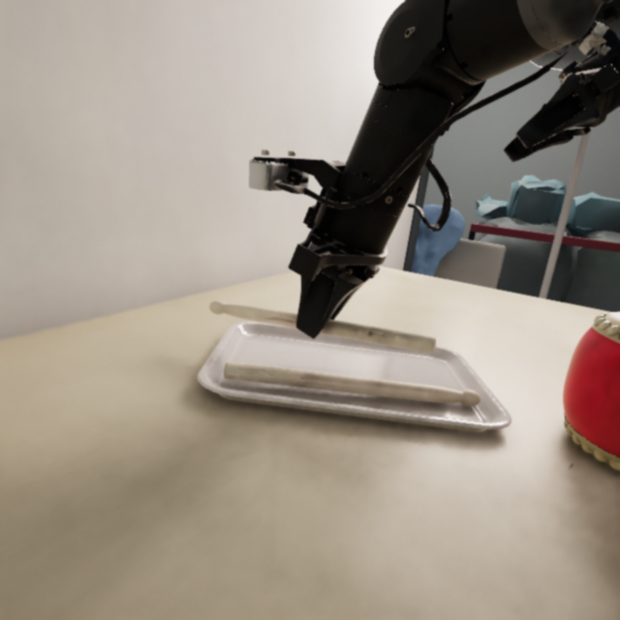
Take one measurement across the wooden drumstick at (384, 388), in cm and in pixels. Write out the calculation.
Real span ≈ 22.5 cm
Opposite edges: (223, 370), (480, 399)
Span in pixels = √((480 - 223)² + (399 - 370)²) = 259 px
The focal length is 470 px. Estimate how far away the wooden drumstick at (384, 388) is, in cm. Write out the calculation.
Depth = focal length · real span / span in pixels = 470 · 22.5 / 259 = 40.8 cm
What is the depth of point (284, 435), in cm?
33.7
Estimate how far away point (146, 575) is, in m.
0.207
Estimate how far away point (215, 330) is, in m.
0.540
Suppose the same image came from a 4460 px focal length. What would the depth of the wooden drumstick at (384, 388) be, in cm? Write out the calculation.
Depth = focal length · real span / span in pixels = 4460 · 22.5 / 259 = 387.5 cm
